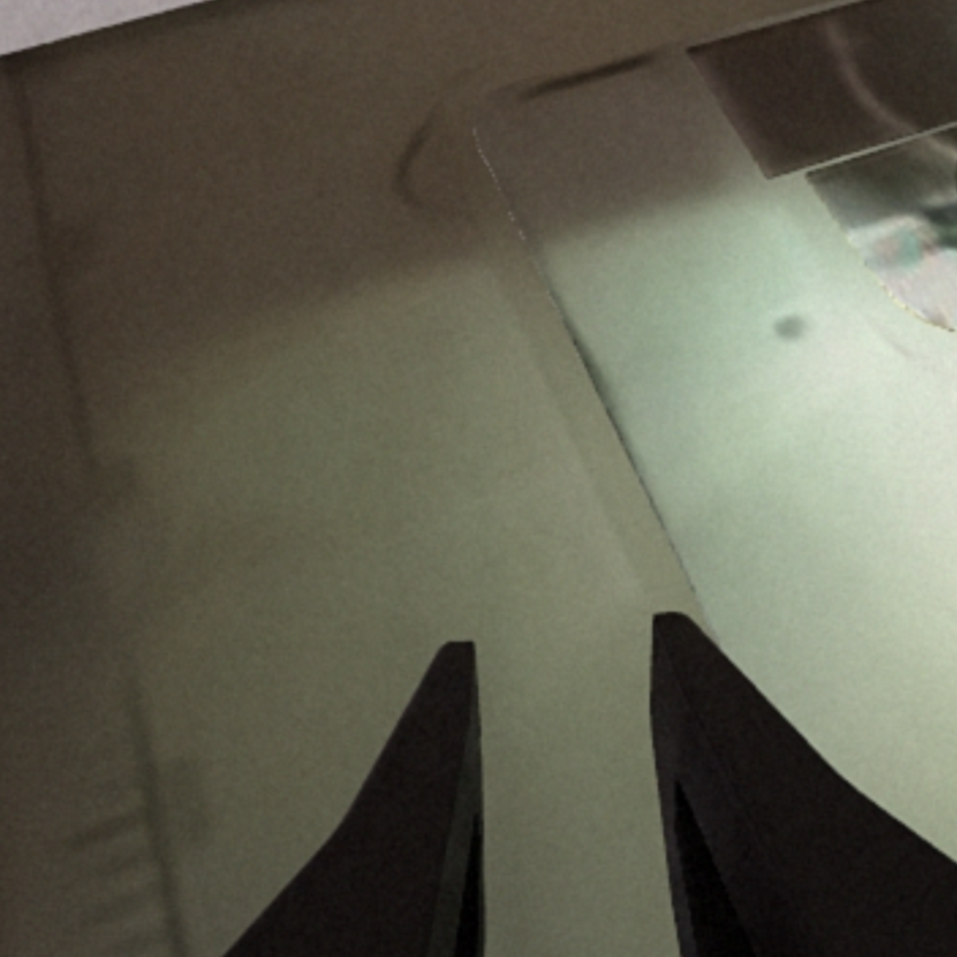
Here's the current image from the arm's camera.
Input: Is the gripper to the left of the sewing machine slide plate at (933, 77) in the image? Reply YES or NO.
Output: YES
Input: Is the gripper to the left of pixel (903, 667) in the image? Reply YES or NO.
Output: YES
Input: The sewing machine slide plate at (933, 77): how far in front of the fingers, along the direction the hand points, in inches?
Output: 5.5
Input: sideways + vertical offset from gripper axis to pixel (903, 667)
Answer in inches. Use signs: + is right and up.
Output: 2.1, -1.4
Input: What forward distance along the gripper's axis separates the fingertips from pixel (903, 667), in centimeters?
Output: 3.9
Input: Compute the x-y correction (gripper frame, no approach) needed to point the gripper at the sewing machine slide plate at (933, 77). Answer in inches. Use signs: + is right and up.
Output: 3.2, 0.8
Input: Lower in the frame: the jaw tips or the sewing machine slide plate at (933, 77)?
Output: the jaw tips
